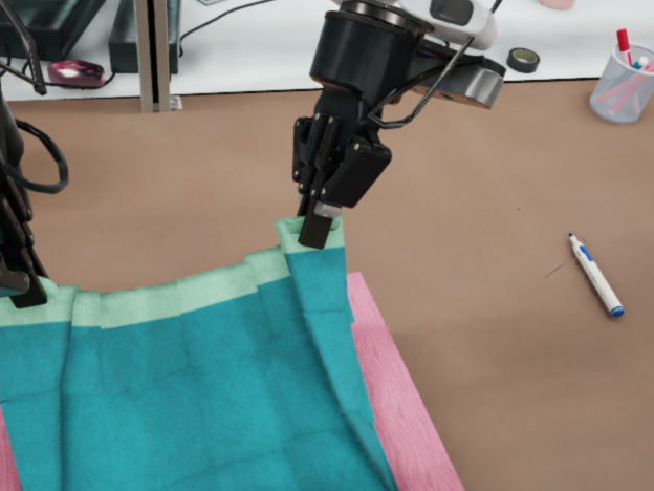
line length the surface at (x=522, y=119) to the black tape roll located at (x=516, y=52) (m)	0.187
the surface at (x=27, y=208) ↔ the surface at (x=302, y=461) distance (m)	0.282
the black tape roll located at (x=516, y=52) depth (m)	1.255
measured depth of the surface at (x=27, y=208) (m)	0.491
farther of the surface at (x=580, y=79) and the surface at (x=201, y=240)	surface at (x=580, y=79)
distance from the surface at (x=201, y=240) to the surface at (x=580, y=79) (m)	0.767
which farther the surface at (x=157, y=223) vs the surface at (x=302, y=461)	surface at (x=157, y=223)
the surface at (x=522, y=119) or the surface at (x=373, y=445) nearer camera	surface at (x=373, y=445)
